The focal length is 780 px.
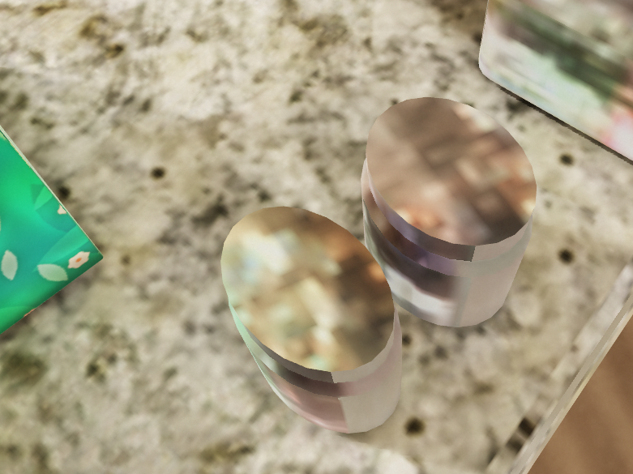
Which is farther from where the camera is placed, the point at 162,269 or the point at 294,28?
the point at 294,28

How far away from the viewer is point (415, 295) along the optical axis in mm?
228

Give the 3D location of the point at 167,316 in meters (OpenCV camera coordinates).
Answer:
(-0.048, 0.026, 0.255)

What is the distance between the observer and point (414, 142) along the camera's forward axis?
0.20m

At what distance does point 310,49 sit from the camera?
11.61 inches

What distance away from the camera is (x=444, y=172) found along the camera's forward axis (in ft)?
0.65

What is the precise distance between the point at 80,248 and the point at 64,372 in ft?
0.13

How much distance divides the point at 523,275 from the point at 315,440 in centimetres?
8.5

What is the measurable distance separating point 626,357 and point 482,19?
34.5 centimetres

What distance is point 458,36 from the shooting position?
293 mm

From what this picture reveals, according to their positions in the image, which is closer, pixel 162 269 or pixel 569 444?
pixel 162 269

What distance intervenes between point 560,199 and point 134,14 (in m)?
0.18

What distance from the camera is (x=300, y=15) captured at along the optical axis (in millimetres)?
302

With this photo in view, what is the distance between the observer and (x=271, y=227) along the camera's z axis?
0.20 m

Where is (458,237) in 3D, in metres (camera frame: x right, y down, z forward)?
(0.035, 0.000, 0.190)

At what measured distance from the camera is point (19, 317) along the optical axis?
0.834 ft
